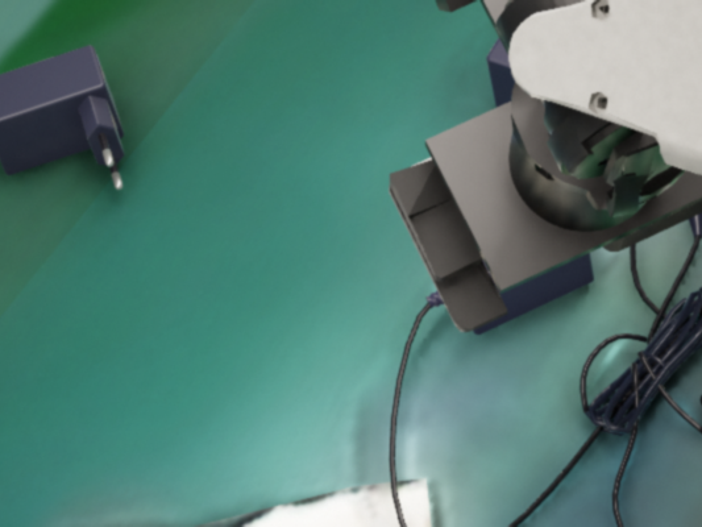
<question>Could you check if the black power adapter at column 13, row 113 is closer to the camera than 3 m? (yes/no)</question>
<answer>yes</answer>
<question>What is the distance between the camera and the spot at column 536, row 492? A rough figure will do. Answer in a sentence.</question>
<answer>Seen from the camera, the spot at column 536, row 492 lies at a depth of 1.2 m.</answer>
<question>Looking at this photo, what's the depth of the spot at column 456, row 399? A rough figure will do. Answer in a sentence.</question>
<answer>The estimated depth of the spot at column 456, row 399 from the camera is 1.3 m.</answer>
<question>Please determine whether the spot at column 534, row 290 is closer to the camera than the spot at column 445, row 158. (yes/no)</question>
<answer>no</answer>
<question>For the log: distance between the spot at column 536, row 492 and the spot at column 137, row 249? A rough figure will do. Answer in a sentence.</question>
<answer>The distance separating the spot at column 536, row 492 and the spot at column 137, row 249 is roughly 0.2 m.</answer>
